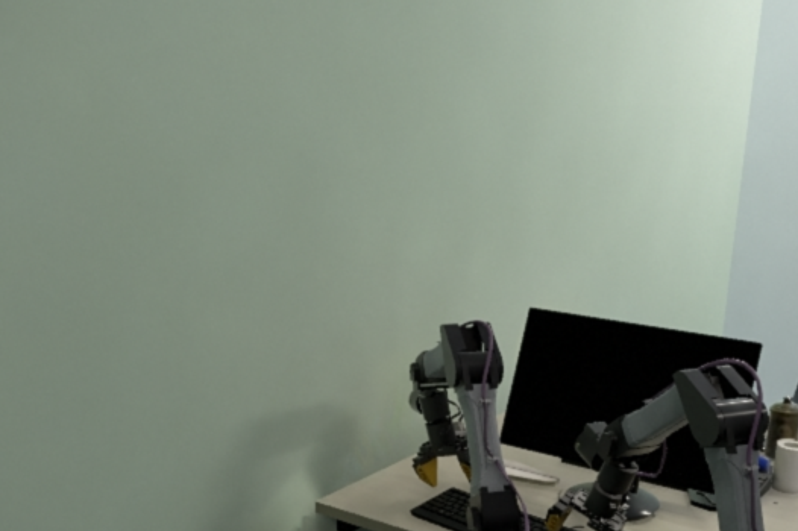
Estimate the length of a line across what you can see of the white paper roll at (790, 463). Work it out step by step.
True size: about 12.4 cm
Edges: (786, 493), (794, 438)
Size in the image = sqrt((794 - 786)^2 + (493 - 438)^2) = 56 px
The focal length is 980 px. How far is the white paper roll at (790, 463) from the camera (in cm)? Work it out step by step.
Distance from the camera = focal length * true size / size in the image = 980 * 12.4 / 56 = 217.0 cm
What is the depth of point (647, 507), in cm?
201.8
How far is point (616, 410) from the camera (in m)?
2.03
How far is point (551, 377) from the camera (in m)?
2.12
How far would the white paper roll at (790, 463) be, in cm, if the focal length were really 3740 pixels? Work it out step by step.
Distance from the camera = focal length * true size / size in the image = 3740 * 12.4 / 56 = 828.1 cm
